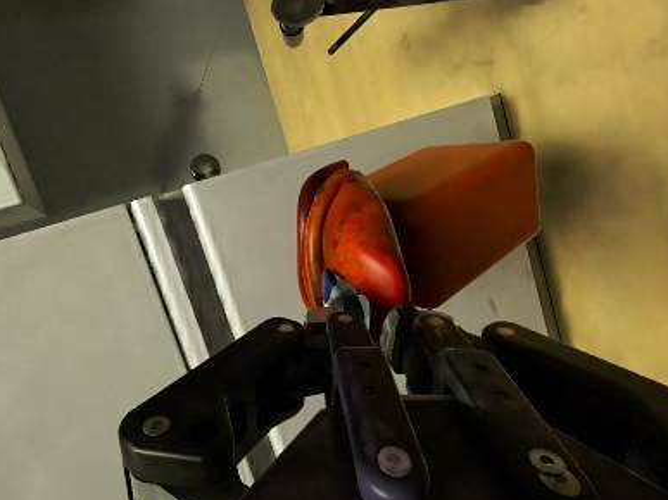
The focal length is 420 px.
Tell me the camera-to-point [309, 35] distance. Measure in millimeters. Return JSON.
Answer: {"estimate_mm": 624}
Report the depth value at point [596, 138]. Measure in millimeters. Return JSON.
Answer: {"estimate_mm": 371}
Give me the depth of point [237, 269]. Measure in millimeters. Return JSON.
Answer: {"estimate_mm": 266}
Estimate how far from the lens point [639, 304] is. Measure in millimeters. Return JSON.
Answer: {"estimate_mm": 391}
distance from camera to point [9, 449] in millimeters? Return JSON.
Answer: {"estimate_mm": 205}
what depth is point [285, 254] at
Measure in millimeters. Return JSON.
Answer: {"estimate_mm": 284}
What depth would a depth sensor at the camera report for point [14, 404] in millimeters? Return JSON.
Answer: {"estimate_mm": 206}
